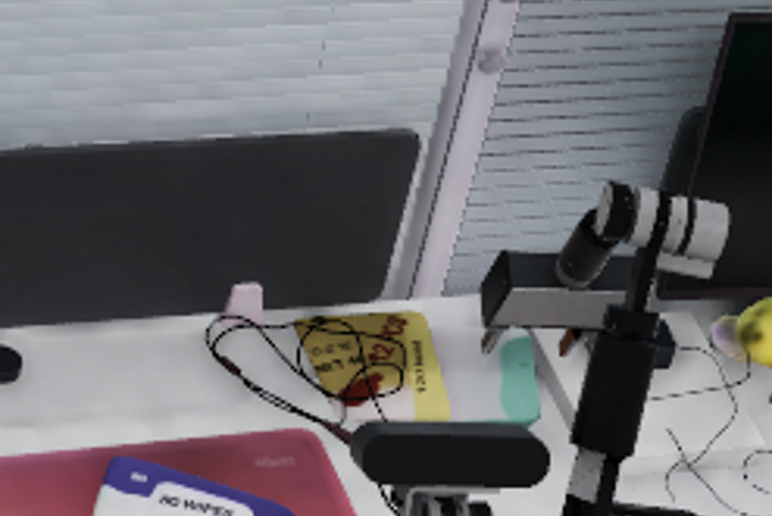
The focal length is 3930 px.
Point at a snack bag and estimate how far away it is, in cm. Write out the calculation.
Pixel: (429, 398)
Endpoints: (316, 372), (436, 365)
Size in the image = √((436 - 316)² + (372 - 365)²) = 120 px
Physical size ≈ 13.1 cm
Depth = focal length × physical size / size in the image = 3930 × 13.1 / 120 = 429.0 cm
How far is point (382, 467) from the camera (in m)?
3.161
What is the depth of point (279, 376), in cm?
421.6
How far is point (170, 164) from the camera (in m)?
4.083
